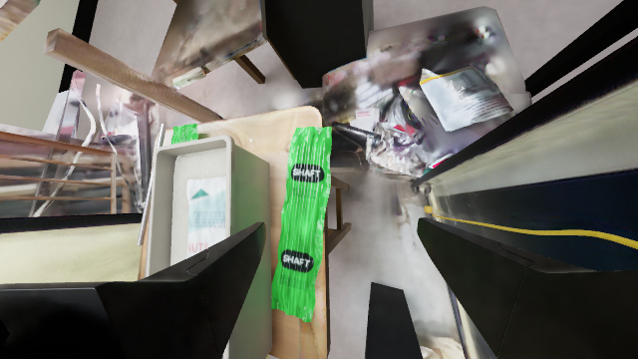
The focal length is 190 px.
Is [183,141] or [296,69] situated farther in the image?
[296,69]

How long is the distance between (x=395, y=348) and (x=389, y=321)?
0.111 metres

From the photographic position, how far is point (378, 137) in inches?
31.68

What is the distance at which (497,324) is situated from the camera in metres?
0.063

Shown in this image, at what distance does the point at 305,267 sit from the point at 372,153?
0.652 meters

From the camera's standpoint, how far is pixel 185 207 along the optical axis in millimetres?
223

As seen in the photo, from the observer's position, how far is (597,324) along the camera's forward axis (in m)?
0.041

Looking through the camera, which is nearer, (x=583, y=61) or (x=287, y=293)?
(x=287, y=293)

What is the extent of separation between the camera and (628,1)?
1.127ft

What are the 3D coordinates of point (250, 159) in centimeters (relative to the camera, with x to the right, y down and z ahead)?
(-8.4, -2.5, 22.8)

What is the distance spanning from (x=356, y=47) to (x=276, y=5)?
1.064 feet

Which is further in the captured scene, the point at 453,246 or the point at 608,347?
the point at 453,246

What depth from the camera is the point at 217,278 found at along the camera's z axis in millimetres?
64

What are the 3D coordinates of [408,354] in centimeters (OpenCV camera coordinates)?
(23.1, 45.4, 48.0)

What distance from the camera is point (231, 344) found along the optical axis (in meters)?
0.169

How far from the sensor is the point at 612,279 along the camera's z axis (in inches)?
1.54

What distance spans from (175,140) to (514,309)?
397mm
